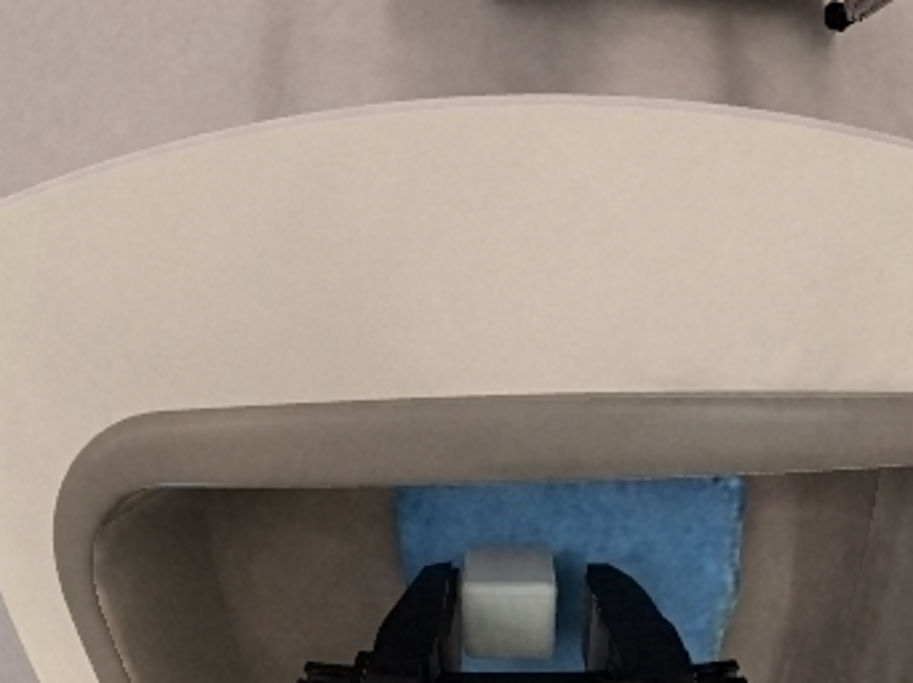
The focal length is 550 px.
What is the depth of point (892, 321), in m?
0.085
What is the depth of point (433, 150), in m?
0.079
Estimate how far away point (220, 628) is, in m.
0.155
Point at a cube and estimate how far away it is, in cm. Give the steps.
Pixel: (524, 577)
Edge pixels: (509, 546), (509, 658)
Size in the image = 658 − 546 = 112 px
Physical size ≈ 3.1 cm
Depth = focal length × physical size ÷ size in the image = 550 × 3.1 ÷ 112 = 15.2 cm
